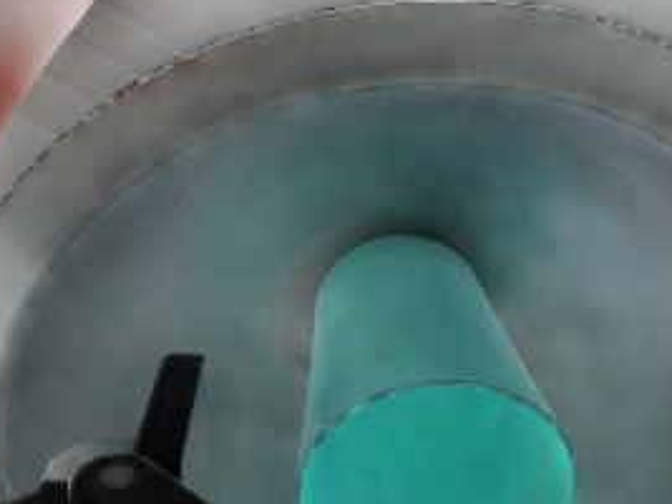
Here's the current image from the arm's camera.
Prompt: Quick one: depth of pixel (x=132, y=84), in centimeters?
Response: I'd estimate 12.7 cm.

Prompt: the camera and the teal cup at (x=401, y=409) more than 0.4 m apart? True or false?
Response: false

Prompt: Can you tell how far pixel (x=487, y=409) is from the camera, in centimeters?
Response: Close to 19.6 cm.

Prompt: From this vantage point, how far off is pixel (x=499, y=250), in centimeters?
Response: Estimated at 20.7 cm.

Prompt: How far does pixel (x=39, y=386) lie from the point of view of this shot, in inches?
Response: 6.6 in or so.

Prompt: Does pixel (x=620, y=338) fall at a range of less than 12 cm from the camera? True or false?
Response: false

